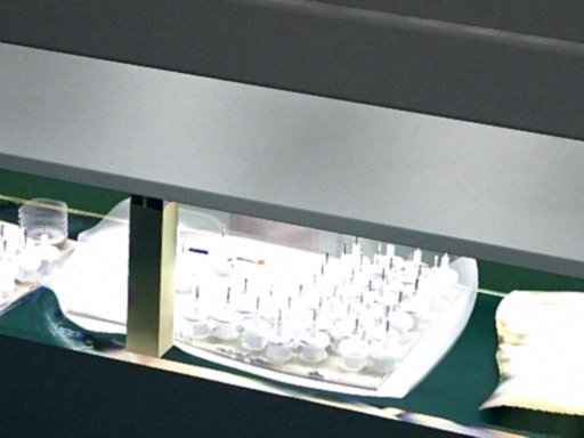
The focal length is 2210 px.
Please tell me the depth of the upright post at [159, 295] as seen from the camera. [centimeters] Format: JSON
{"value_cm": 251}
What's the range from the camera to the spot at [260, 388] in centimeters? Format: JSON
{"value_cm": 248}
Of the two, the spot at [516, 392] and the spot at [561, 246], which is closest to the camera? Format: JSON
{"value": "spot at [561, 246]"}
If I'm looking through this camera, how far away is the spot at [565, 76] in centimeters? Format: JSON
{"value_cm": 143}
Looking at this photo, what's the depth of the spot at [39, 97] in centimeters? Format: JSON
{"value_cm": 209}
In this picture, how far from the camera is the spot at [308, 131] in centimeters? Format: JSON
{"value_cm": 204}
